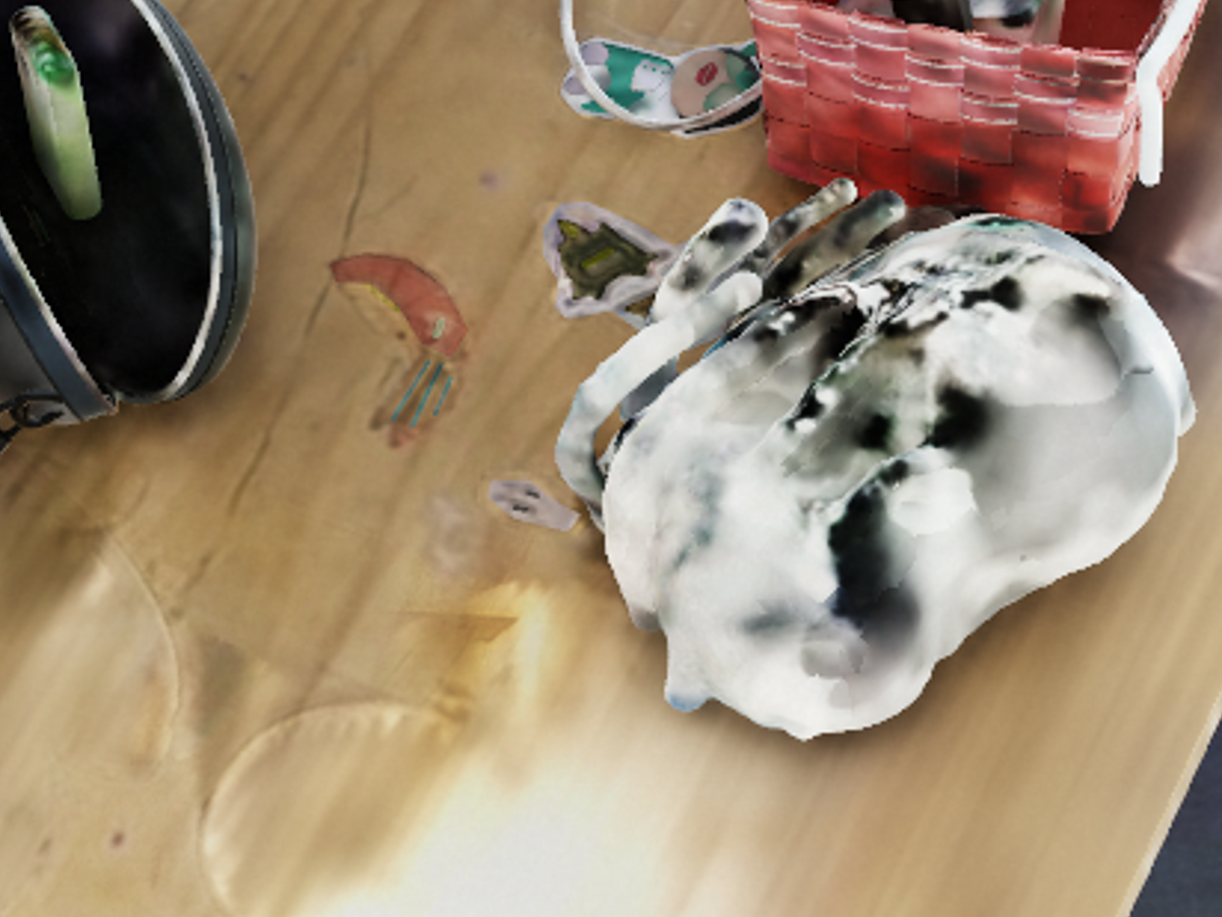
the crumpled bag at (799, 592) width, estimated: 16 centimetres.
the crumpled bag at (799, 592) range from camera: 165 centimetres.
